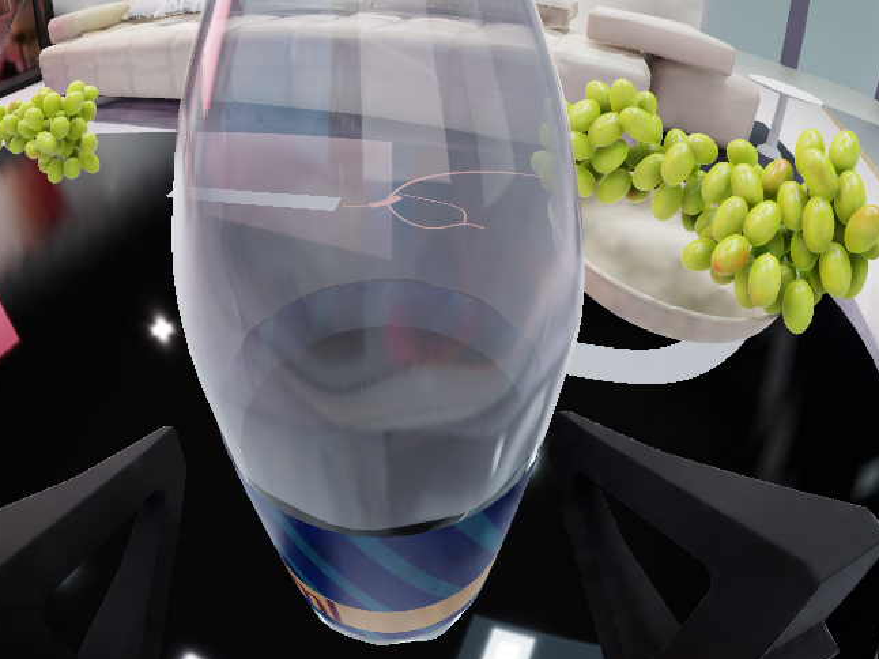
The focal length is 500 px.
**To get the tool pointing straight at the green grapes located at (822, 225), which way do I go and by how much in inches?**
right 9.7, up 1.1

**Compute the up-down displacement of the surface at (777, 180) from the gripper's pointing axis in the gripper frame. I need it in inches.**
up 1.7

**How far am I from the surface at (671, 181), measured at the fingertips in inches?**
10.7

